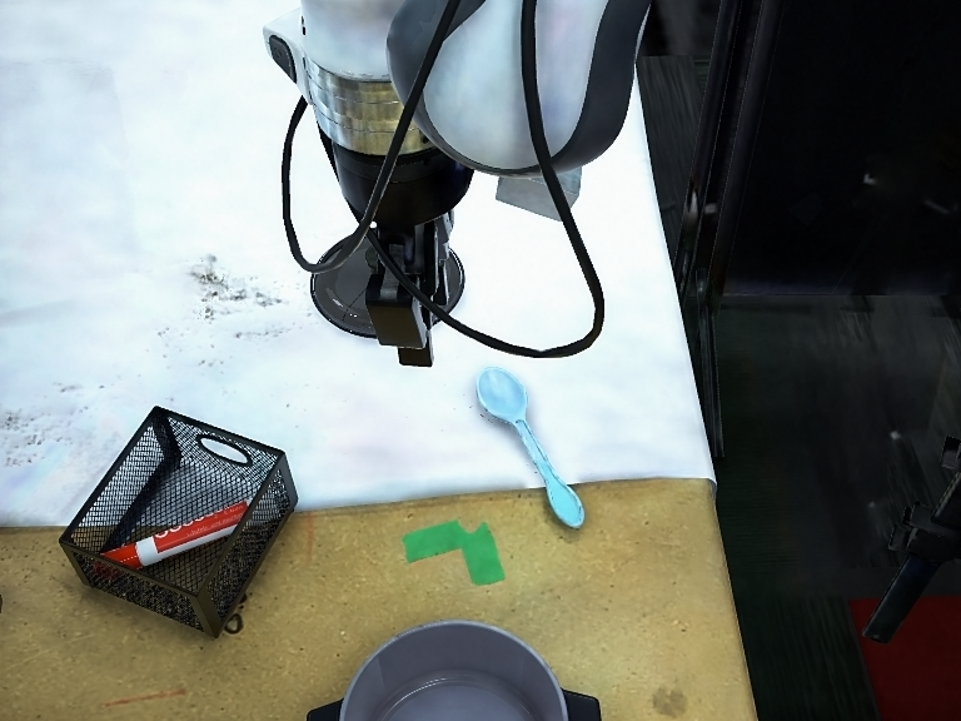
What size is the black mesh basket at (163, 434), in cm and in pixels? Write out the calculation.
Real span ≈ 12.3 cm
Edge pixels: (130, 602), (231, 432)
Span in pixels = √((231 - 130)² + (602 - 432)²) = 198 px
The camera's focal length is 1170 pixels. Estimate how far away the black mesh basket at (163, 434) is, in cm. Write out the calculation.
Distance from the camera = focal length · real span / span in pixels = 1170 · 12.3 / 198 = 72.7 cm
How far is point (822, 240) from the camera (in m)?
1.728
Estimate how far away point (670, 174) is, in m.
2.158
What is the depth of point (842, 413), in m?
1.781
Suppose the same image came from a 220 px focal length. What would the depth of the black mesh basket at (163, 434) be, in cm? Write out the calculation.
Distance from the camera = focal length · real span / span in pixels = 220 · 12.3 / 198 = 13.7 cm
